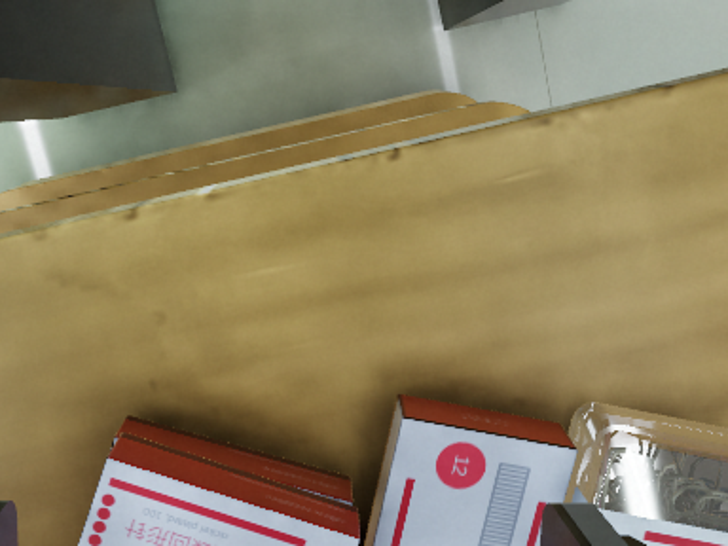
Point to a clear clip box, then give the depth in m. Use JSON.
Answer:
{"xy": [594, 421], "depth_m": 0.205}

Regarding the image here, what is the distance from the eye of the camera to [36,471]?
21.3cm

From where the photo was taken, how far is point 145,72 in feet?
2.99

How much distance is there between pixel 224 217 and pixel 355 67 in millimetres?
948

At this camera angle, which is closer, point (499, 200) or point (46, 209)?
point (499, 200)

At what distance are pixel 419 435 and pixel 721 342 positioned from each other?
74mm

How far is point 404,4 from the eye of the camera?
1.11 m

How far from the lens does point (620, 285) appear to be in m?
0.21

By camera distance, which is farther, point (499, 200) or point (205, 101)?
point (205, 101)

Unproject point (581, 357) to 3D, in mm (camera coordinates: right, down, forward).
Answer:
(49, 19, 216)

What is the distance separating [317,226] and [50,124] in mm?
994

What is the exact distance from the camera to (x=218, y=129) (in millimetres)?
1131

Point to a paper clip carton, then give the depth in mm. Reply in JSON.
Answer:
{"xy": [289, 474], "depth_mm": 207}

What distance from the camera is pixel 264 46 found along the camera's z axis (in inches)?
43.85

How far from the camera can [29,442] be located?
8.35 inches

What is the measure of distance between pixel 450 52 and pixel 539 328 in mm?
955

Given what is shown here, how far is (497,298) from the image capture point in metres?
0.21

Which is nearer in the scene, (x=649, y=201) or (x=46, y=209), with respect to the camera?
(x=649, y=201)

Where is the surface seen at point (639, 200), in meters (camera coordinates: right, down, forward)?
(0.061, -0.016, 0.211)
